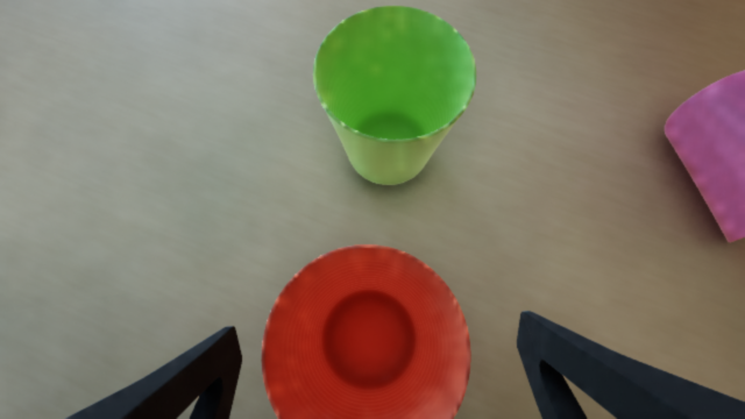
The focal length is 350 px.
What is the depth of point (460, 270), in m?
0.224
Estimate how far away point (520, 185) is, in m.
0.241
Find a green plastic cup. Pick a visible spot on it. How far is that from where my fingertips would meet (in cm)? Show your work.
Where the fingertips would meet: pixel (379, 334), depth ≈ 11.3 cm
Green plastic cup: pixel (380, 59), depth ≈ 20.7 cm
Forward = object depth - fingertip depth = 20.7 - 11.3 = 9.4 cm
Right of the fingertips ≈ 0.2 cm
Down from the fingertips ≈ -12.7 cm
Distance = √(forward² + right² + down²) = √(9.4² + 0.2² + (-12.7)²) = 15.8 cm
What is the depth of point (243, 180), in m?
0.243
